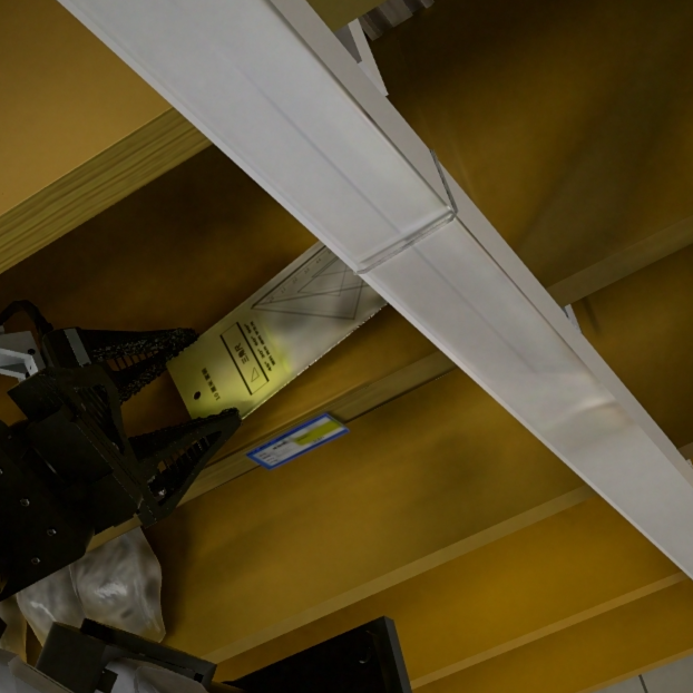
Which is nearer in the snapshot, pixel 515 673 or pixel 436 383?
pixel 436 383

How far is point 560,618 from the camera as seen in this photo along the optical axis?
1.18 metres

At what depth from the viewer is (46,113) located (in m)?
0.55

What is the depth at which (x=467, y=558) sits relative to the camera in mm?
1257

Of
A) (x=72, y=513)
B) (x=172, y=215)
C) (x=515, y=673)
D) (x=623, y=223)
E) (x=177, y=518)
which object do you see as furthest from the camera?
(x=515, y=673)

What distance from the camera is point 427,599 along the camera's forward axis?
49.66 inches

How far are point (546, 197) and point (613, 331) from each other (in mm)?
290

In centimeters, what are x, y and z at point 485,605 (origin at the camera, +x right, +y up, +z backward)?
(14.7, -27.4, -122.5)

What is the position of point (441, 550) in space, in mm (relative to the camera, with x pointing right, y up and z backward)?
(80, -171, -971)

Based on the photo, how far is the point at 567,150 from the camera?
0.72 m

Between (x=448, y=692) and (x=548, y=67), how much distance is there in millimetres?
979

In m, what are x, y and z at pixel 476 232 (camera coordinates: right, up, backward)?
(0.064, 0.056, -0.567)

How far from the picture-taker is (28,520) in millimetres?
452

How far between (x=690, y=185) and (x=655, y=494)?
0.29 metres

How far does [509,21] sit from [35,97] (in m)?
0.36

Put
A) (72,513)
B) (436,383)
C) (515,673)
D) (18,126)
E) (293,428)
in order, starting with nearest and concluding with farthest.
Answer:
(72,513)
(18,126)
(293,428)
(436,383)
(515,673)

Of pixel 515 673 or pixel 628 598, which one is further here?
pixel 515 673

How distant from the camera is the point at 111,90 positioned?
0.53 meters

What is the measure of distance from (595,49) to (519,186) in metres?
0.10

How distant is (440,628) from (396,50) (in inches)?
26.12

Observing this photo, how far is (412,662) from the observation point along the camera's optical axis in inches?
48.84

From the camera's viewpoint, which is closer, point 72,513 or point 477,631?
point 72,513

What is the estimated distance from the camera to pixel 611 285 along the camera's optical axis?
0.99m
